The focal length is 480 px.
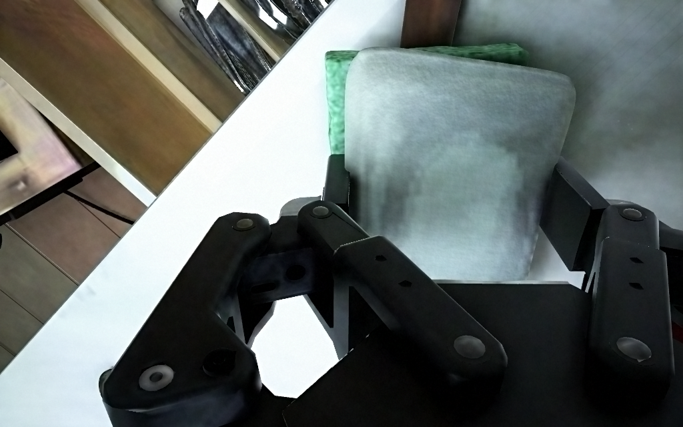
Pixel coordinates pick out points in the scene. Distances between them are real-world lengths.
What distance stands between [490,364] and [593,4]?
5.37 inches

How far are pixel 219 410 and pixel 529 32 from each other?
153 millimetres

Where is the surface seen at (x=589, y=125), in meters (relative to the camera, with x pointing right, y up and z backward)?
(0.090, 0.032, -0.174)

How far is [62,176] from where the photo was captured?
532 millimetres

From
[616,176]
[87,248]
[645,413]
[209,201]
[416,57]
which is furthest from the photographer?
[87,248]

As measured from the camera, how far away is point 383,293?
87 millimetres

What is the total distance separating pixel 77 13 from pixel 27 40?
0.070m

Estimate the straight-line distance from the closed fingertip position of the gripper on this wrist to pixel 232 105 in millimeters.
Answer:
269

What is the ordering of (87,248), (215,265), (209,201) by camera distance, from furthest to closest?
(87,248), (209,201), (215,265)

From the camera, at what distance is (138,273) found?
0.905 ft

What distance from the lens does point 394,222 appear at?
0.149m

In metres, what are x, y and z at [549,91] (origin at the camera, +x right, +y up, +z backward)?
(0.061, 0.035, -0.140)

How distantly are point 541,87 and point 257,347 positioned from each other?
0.694ft

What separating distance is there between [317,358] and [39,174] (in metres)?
0.438

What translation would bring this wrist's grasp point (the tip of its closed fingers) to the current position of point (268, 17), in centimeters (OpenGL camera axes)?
(-8.8, 12.8, -17.9)

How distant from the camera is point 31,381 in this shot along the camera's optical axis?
1.206 feet

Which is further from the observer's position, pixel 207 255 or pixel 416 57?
pixel 416 57

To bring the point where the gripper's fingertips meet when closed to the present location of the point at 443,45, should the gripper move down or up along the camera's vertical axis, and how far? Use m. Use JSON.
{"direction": "up", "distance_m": 0.043}

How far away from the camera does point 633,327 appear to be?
0.260ft

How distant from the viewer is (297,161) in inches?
8.37

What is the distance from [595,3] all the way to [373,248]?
120 millimetres

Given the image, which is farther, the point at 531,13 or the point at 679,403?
the point at 531,13

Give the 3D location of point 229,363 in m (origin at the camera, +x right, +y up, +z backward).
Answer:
(-0.018, -0.024, -0.076)

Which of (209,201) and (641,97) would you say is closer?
(641,97)

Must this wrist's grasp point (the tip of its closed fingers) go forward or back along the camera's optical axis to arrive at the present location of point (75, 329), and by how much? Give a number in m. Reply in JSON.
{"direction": "forward", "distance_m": 0.147}

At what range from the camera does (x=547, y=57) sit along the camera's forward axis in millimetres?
167

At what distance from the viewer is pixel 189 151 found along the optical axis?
41.9 centimetres
